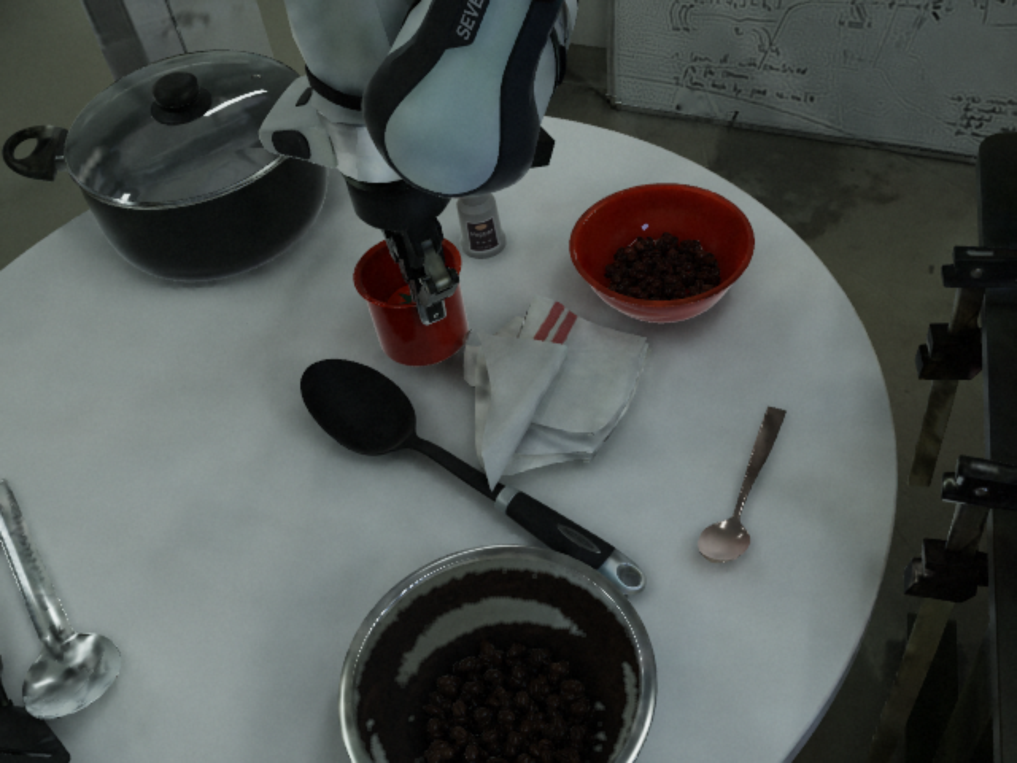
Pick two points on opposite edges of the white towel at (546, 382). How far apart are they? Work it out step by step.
Physical span ≈ 16.2 cm
Edges: (475, 403), (651, 352)
Apparent span = √((651 − 475)² + (403 − 352)²) = 183 px
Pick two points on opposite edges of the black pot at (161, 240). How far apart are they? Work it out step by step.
Physical span ≈ 20.8 cm
Edges: (108, 240), (322, 206)
Apparent span = √((322 − 108)² + (240 − 206)²) = 217 px
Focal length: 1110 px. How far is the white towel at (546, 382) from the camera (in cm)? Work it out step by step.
Distance = focal length × physical span / apparent span = 1110 × 16.2 / 183 = 98.3 cm
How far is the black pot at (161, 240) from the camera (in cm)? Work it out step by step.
Distance = focal length × physical span / apparent span = 1110 × 20.8 / 217 = 106.4 cm
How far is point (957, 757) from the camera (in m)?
1.097
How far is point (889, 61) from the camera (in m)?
2.137
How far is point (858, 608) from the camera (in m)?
0.781
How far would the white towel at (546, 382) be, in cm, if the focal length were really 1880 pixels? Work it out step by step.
Distance = focal length × physical span / apparent span = 1880 × 16.2 / 183 = 166.4 cm
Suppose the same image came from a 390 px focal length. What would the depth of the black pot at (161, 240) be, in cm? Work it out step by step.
Distance = focal length × physical span / apparent span = 390 × 20.8 / 217 = 37.4 cm
